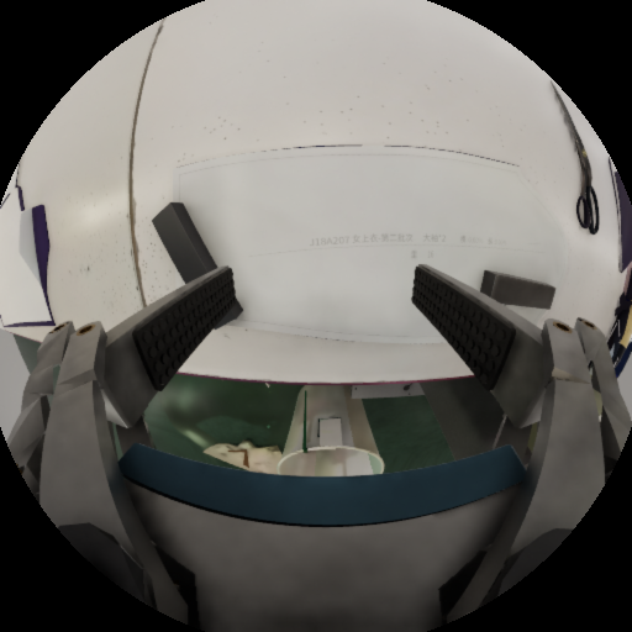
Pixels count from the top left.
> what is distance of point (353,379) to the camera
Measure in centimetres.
30.6
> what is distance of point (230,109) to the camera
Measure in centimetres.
17.2
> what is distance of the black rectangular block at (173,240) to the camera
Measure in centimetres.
20.8
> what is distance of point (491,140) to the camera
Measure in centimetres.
16.8
